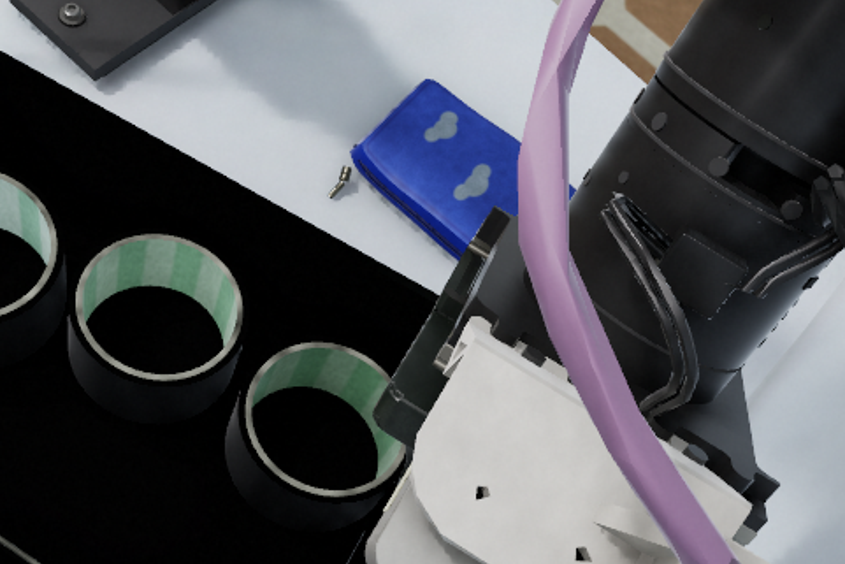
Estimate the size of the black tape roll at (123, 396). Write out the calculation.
True span: about 9.8 cm
Opposite edges: (158, 228), (158, 425)
Span in the image = 425 - 228 = 197 px
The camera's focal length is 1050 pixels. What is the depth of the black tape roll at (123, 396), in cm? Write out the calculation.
Depth = focal length * true span / span in the image = 1050 * 9.8 / 197 = 52.2 cm
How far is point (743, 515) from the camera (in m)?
0.184
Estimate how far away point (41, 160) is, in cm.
54.5
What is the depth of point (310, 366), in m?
0.539
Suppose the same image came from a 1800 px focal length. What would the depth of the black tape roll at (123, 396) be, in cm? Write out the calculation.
Depth = focal length * true span / span in the image = 1800 * 9.8 / 197 = 89.5 cm
